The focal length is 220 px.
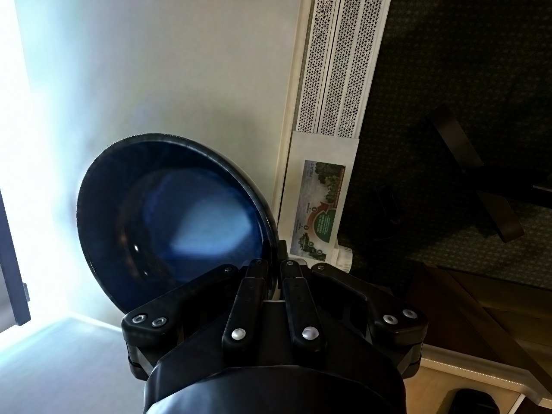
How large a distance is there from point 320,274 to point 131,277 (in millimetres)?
208

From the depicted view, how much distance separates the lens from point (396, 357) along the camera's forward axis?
0.08m

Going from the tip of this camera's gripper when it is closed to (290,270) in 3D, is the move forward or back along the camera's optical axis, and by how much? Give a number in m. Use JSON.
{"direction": "back", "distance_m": 0.055}

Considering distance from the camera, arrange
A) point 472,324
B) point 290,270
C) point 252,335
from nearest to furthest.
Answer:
point 252,335, point 290,270, point 472,324

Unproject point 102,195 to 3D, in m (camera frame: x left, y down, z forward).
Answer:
(0.159, -0.011, 0.197)

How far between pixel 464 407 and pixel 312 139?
0.53m

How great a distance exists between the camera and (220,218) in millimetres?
225

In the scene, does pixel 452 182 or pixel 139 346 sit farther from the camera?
pixel 452 182

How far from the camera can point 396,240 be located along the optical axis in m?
1.02

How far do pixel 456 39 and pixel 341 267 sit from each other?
0.97m

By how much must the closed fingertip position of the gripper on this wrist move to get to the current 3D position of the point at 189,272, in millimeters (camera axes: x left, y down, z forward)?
(96, 38, 64)

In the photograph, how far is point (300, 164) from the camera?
16.40 inches

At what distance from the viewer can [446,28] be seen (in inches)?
31.25

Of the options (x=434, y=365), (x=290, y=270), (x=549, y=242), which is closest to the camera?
(x=290, y=270)

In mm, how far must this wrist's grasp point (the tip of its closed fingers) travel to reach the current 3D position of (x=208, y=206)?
91

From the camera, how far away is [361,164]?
96.8cm

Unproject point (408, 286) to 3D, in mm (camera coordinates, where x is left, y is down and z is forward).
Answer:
(-657, 392, 1067)

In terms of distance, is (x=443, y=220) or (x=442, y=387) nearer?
(x=442, y=387)

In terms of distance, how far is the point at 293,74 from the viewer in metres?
0.32

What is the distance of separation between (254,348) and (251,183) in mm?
103

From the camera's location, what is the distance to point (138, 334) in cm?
8.3

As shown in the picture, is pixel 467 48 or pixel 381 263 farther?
pixel 381 263

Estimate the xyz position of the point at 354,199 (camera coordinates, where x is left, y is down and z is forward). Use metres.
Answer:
(-0.368, -0.033, 1.013)

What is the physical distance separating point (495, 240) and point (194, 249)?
126.5cm

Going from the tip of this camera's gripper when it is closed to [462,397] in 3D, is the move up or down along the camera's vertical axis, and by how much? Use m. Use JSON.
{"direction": "down", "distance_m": 0.293}

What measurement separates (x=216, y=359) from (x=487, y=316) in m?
0.94

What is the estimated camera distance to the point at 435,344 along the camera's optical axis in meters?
0.75
